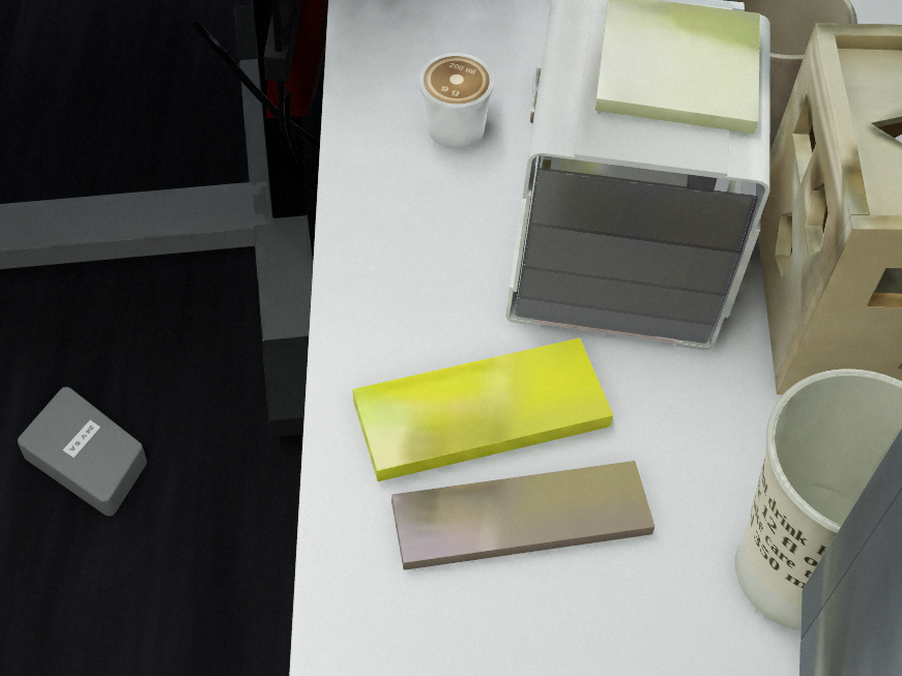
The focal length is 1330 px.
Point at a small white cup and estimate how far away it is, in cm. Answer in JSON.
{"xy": [467, 82], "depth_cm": 79.6}
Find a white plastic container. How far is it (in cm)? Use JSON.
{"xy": [641, 271], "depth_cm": 67.7}
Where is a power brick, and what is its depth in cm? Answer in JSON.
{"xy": [74, 446], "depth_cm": 152.4}
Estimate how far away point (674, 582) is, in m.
0.652
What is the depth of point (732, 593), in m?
0.648
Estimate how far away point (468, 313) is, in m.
0.750
